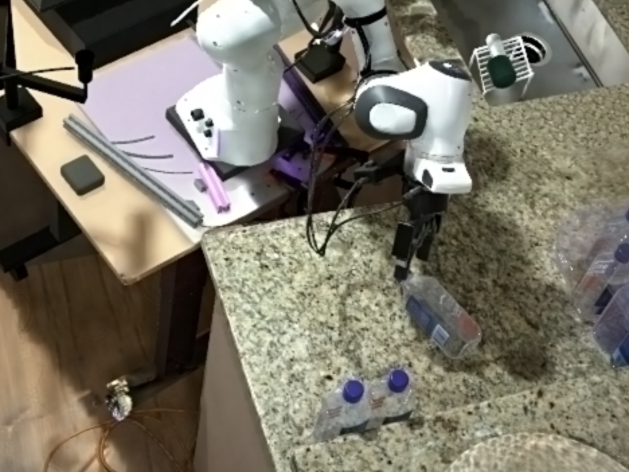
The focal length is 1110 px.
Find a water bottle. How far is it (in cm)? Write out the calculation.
Position in the image: (436, 313)
Endpoints: (423, 328), (454, 299)
Apparent size = √((454 - 423)² + (328 - 299)²) = 42 px
Real size ≈ 7.1 cm
Depth = focal length × real size / apparent size = 1110 × 7.1 / 42 = 187.6 cm
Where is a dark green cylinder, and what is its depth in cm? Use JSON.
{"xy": [501, 63], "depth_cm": 229.4}
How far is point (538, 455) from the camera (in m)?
1.63
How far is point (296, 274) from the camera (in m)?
1.94
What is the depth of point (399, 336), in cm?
187.9
